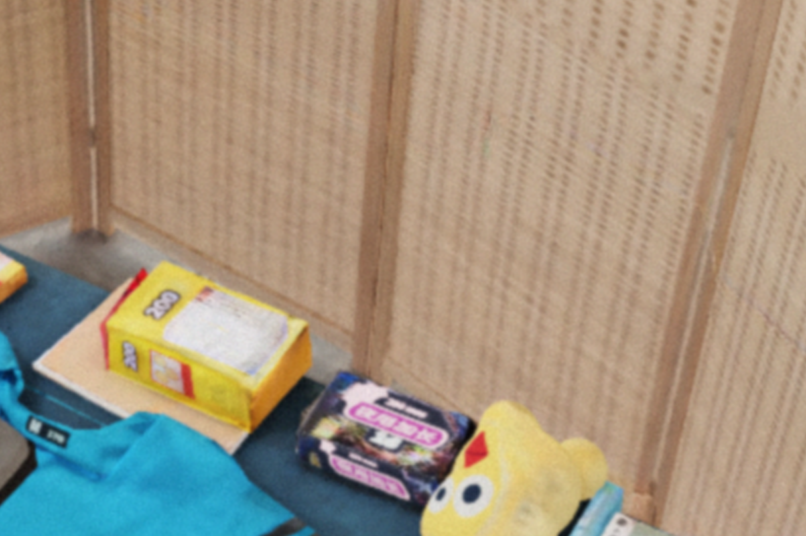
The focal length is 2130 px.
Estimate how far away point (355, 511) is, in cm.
192.7
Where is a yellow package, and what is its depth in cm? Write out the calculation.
Position in the image: (166, 343)
Edges: (114, 304), (293, 384)
Span in pixels = √((293 − 114)² + (384 − 304)²) = 196 px
Actual span ≈ 18.2 cm
Depth = focal length × actual span / span in pixels = 2130 × 18.2 / 196 = 197.8 cm
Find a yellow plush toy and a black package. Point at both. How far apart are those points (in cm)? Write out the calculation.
Yellow plush toy: at (525, 489), depth ≈ 184.0 cm
Black package: at (387, 428), depth ≈ 193.9 cm
Difference in the image plane ≈ 13.4 cm
Depth difference = 193.9 − 184.0 = 9.9 cm
Distance = √(difference in the image plane² + depth difference²) = √(13.4² + 9.9²) = 16.7 cm
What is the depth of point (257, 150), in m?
2.96
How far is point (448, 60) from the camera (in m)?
2.62
